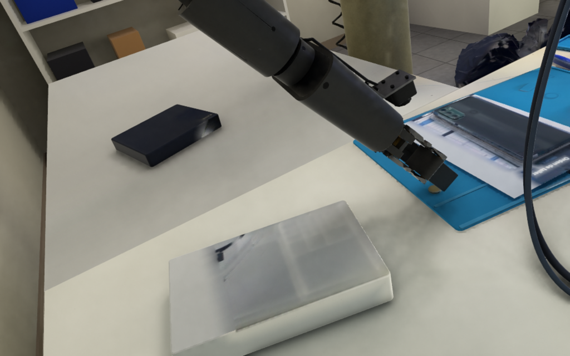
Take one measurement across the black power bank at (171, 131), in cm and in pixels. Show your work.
Actual size ~ 16.5 cm
Edge pixels: (127, 155), (209, 111)
Size in the image = sqrt((209 - 127)**2 + (155 - 111)**2) = 93 px
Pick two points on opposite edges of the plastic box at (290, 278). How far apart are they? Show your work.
Actual size ~ 19.3 cm
Edge pixels: (169, 320), (375, 249)
Size in the image = sqrt((375 - 169)**2 + (320 - 249)**2) = 218 px
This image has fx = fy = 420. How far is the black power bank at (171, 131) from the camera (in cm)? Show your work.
Depth = focal length * actual size / size in the image = 420 * 16.5 / 93 = 74.5 cm
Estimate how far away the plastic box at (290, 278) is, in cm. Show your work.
Depth = focal length * actual size / size in the image = 420 * 19.3 / 218 = 37.2 cm
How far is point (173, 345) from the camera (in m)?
0.340
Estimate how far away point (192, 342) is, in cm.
33.8
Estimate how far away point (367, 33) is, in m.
0.971
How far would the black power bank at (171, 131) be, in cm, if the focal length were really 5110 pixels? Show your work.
Depth = focal length * actual size / size in the image = 5110 * 16.5 / 93 = 906.6 cm
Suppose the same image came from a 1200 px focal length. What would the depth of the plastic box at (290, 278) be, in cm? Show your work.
Depth = focal length * actual size / size in the image = 1200 * 19.3 / 218 = 106.2 cm
